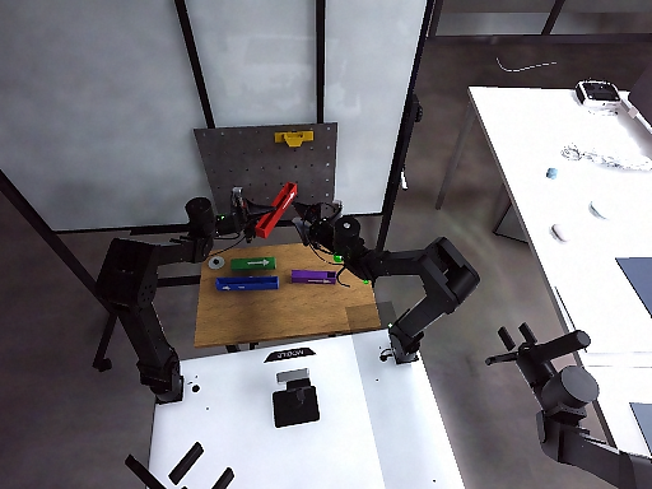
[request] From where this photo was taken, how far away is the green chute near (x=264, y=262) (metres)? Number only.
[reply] 1.213
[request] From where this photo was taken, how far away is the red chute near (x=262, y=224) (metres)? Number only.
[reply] 0.999
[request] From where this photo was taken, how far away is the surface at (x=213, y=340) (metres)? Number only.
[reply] 1.079
